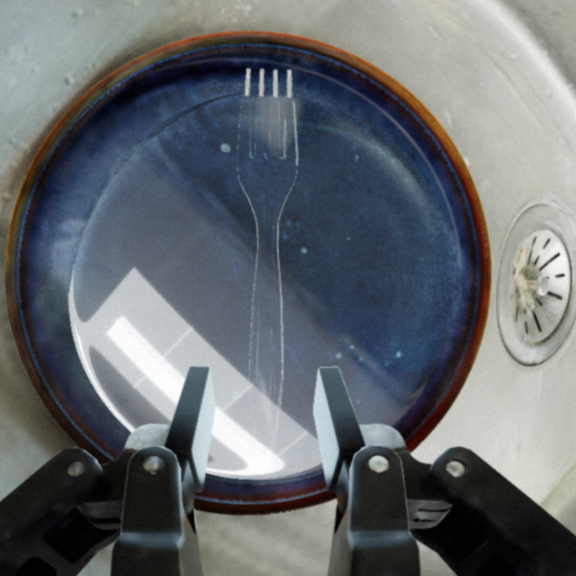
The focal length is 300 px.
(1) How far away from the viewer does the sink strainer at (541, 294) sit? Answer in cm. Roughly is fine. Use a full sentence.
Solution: The sink strainer at (541, 294) is at a depth of 17 cm.
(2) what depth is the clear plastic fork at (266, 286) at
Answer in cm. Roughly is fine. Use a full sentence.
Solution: The clear plastic fork at (266, 286) is at a depth of 11 cm.
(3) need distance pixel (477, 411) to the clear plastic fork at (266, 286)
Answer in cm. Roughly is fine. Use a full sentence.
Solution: Measured in 3D, the distance from pixel (477, 411) to the clear plastic fork at (266, 286) is 17 cm.
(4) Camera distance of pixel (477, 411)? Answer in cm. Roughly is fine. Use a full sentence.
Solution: The distance between the lens and pixel (477, 411) is 17 cm.
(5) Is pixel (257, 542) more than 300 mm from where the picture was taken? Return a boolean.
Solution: False
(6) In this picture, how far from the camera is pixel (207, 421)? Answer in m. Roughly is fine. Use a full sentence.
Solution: Seen from the camera, pixel (207, 421) lies at a depth of 0.09 m.
